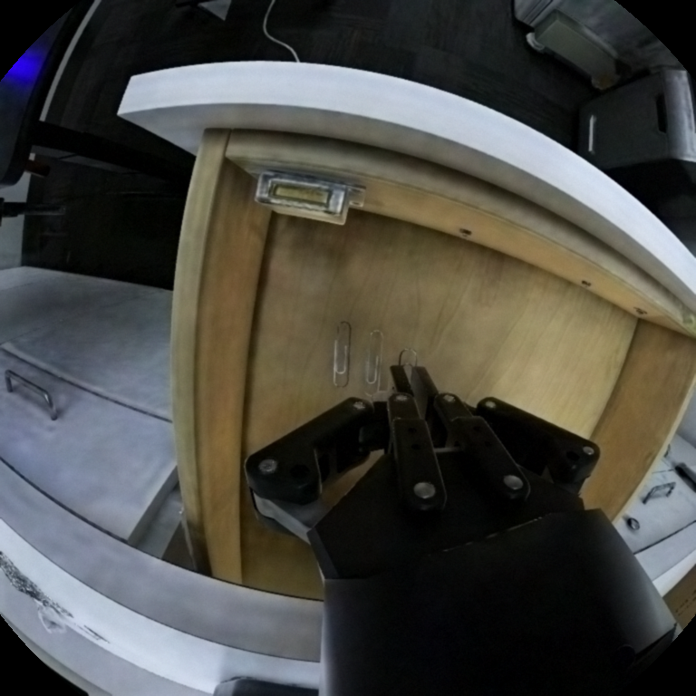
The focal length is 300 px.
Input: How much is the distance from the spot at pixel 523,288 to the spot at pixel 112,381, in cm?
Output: 43.8
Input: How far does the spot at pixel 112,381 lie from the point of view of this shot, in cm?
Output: 29.3
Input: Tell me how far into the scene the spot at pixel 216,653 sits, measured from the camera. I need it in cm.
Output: 9.1
